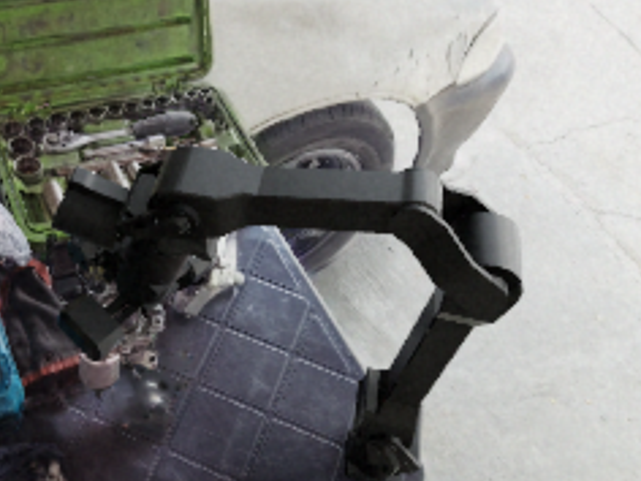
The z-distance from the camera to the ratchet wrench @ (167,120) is 116.4 centimeters.
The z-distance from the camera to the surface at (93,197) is 63.4 centimeters.
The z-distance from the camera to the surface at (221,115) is 123.4 centimeters.
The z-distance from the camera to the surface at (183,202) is 59.9 centimeters.
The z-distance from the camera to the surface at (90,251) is 70.7 centimeters.
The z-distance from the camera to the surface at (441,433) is 178.8 centimeters.
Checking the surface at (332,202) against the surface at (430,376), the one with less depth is the surface at (332,202).
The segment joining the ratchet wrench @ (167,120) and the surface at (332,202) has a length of 63.8 centimeters.
